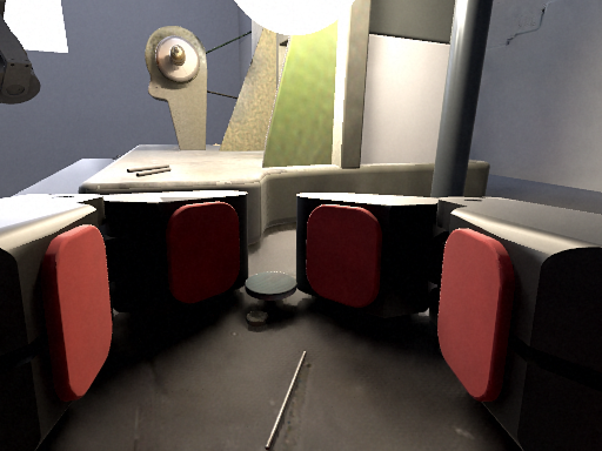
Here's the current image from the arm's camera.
- Do you think the dark grey cylinder at pixel x=476, y=25 or point x=279, y=163 is closer to the camera?
- the dark grey cylinder at pixel x=476, y=25
- Which is more close to camera, point x=379, y=109 or point x=519, y=199?
- point x=379, y=109
- i need the depth for point x=574, y=67
- 0.453 metres
- How far is point x=196, y=392 from the dark grey cylinder at pixel x=476, y=25?
- 0.224 metres
- What's the distance from my viewpoint to point x=506, y=321?
- 0.065 metres
- What's the z-distance of point x=196, y=392 from the camera?
- 0.098 metres
- What's the camera depth reading for point x=242, y=233?
- 0.140 metres
